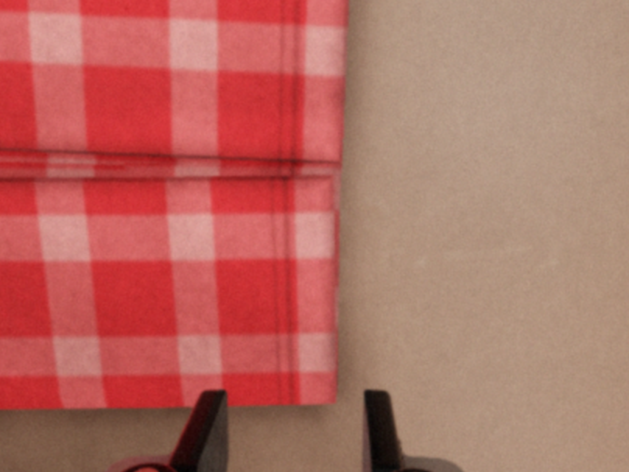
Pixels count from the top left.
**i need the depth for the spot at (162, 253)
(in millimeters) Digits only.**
210

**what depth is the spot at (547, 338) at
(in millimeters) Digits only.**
226

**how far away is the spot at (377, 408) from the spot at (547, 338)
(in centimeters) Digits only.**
10.2

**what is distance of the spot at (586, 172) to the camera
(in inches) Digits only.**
8.3

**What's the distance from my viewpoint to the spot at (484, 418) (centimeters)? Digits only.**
23.3

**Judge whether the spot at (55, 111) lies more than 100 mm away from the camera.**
yes

